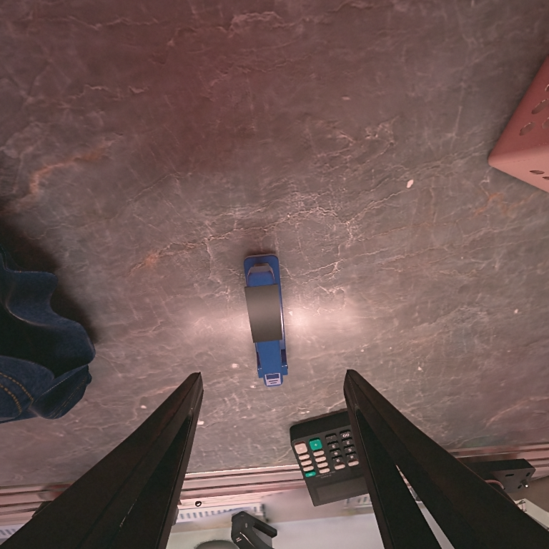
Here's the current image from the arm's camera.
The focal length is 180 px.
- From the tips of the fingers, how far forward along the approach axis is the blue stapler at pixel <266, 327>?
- 6.8 centimetres
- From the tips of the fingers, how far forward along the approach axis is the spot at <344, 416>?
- 10.2 centimetres
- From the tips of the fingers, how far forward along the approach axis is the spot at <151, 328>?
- 11.4 centimetres
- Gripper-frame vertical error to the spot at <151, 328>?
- Down 6.0 centimetres
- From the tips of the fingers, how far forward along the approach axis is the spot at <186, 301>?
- 11.9 centimetres
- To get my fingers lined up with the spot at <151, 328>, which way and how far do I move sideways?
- Left 14.3 centimetres
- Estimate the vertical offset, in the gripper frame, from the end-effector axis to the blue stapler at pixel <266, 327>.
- Down 2.2 centimetres
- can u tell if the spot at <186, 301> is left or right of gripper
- Left
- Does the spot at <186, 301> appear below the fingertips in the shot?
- No
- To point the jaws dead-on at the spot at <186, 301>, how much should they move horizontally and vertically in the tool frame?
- Left 9.7 centimetres, down 2.6 centimetres
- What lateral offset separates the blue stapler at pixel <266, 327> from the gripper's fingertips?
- Left 0.6 centimetres
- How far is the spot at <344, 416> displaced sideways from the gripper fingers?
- Right 10.5 centimetres
